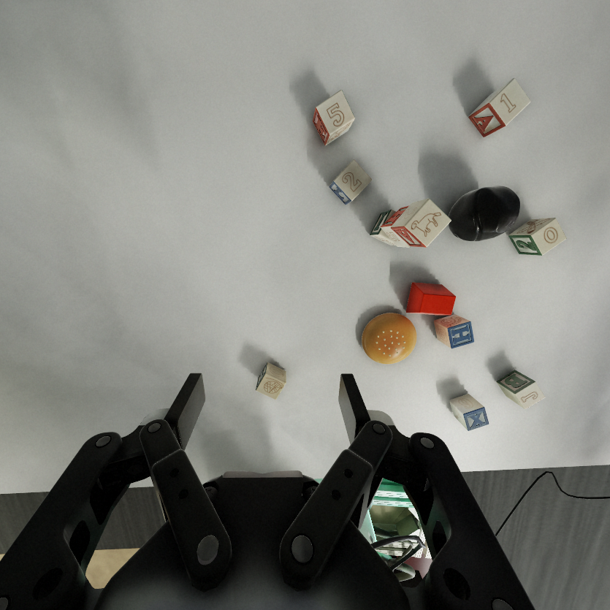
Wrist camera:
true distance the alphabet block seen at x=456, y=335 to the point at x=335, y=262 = 174 mm
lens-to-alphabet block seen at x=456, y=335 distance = 327 mm
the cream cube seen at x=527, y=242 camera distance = 312 mm
